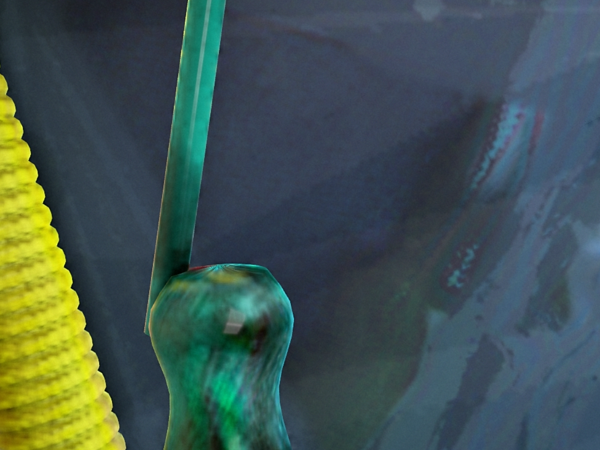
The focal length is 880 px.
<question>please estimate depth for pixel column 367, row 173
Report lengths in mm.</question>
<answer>190 millimetres</answer>
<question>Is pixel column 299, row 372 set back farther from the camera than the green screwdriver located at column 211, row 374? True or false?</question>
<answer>true</answer>
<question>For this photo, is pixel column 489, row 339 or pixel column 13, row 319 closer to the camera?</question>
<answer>pixel column 13, row 319</answer>
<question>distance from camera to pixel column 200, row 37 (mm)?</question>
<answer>109 millimetres</answer>
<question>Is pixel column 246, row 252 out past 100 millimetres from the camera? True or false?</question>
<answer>true</answer>
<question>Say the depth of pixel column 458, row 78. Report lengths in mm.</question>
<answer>187 millimetres</answer>
